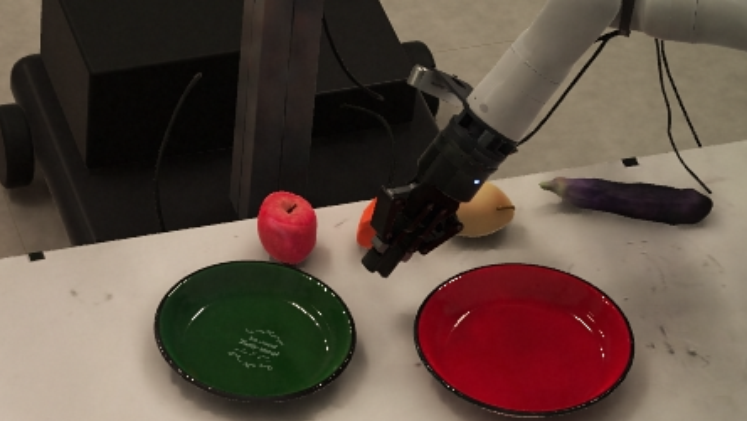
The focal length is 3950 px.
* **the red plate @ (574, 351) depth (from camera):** 14.6 feet
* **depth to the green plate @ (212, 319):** 14.6 feet
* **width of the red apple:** 0.2 feet
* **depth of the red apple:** 14.7 feet
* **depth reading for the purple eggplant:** 15.1 feet
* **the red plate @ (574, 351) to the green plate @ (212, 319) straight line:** 1.3 feet
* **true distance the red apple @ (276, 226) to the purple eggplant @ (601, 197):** 1.3 feet
